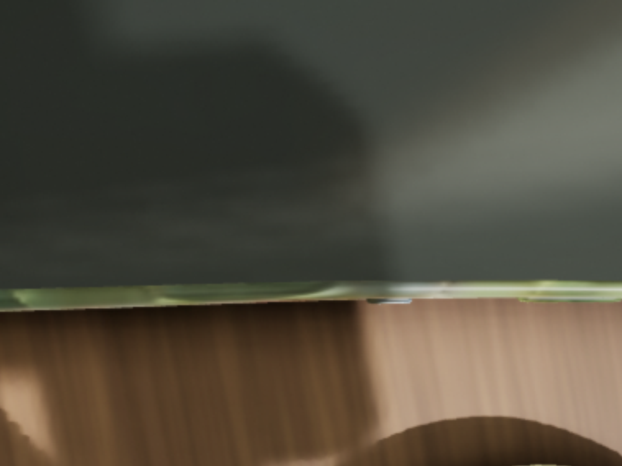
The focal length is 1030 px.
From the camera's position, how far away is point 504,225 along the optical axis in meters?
0.191

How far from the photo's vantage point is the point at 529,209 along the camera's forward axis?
0.192 metres

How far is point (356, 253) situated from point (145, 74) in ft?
0.161

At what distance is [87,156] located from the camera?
0.184 meters

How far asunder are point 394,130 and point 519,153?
0.024 m

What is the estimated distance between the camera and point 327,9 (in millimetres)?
190

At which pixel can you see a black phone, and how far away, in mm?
(205, 81), 187 mm

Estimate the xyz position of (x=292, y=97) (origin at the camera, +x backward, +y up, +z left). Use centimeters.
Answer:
(-18.8, 2.4, 0.3)

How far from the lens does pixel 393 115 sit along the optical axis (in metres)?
0.190

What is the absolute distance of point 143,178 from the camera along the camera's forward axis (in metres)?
0.185

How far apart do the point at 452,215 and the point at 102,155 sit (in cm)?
6.4

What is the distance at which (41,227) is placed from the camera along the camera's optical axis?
0.182 meters

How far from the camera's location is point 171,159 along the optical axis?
185 mm

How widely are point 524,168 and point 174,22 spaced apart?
0.069 m

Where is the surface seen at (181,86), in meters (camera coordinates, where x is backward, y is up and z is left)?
(-0.186, 0.026, 0.023)
